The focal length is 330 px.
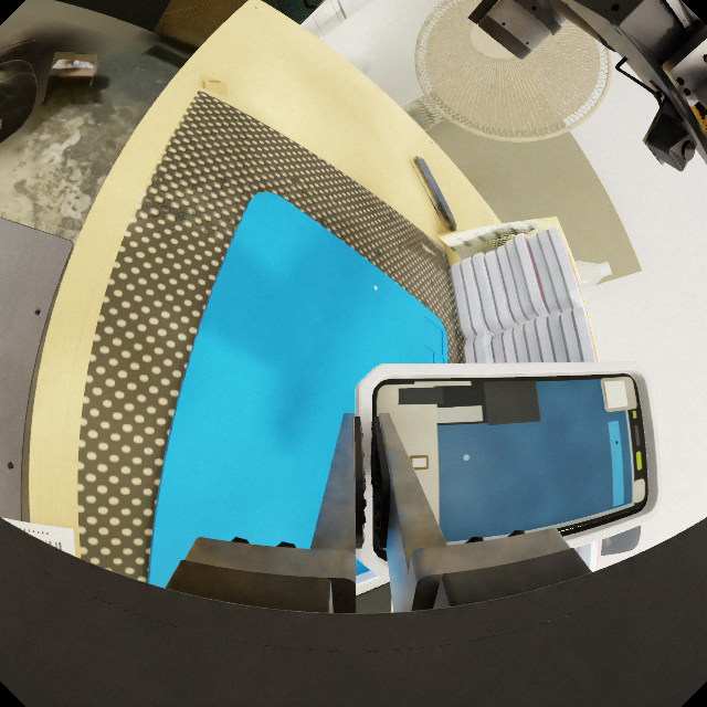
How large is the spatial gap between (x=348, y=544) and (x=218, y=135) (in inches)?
8.64

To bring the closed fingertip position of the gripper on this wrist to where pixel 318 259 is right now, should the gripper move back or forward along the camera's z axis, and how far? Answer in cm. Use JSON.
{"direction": "forward", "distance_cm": 7.8}

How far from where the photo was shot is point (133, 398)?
0.361ft

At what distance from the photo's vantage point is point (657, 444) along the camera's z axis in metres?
0.119

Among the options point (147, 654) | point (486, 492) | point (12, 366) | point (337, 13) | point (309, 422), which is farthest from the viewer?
point (337, 13)

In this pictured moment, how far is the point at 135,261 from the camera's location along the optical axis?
0.393 ft

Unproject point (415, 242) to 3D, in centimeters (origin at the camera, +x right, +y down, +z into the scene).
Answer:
(6.1, -10.9, 31.1)

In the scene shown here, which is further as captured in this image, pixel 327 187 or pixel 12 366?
pixel 12 366

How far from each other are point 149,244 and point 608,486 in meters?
0.243

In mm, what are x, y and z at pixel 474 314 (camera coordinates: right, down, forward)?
(124, -40, 323)

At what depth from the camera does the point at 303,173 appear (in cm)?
21.3

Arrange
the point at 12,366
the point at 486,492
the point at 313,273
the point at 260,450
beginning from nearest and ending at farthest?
the point at 486,492
the point at 260,450
the point at 313,273
the point at 12,366

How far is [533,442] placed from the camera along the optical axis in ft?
0.415

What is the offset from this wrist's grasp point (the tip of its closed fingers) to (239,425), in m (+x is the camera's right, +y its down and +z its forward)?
(-0.055, -0.002, 0.017)

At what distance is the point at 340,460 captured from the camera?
85mm

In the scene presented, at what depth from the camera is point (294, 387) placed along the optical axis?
165 mm

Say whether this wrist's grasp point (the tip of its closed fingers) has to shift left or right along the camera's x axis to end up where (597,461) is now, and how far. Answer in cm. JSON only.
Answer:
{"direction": "right", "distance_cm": 11.1}

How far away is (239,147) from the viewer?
0.175 meters

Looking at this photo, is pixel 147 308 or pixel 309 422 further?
pixel 309 422

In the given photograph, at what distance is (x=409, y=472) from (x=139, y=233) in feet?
0.480

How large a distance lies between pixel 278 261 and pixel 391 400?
9.9 centimetres

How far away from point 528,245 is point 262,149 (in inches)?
10.76

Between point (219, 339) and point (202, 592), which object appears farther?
point (219, 339)

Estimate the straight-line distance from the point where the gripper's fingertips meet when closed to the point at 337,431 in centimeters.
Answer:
6.0

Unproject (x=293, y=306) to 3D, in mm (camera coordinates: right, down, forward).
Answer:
(-32, -25, 176)

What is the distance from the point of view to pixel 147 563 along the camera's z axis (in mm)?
94

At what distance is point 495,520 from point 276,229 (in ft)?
0.606
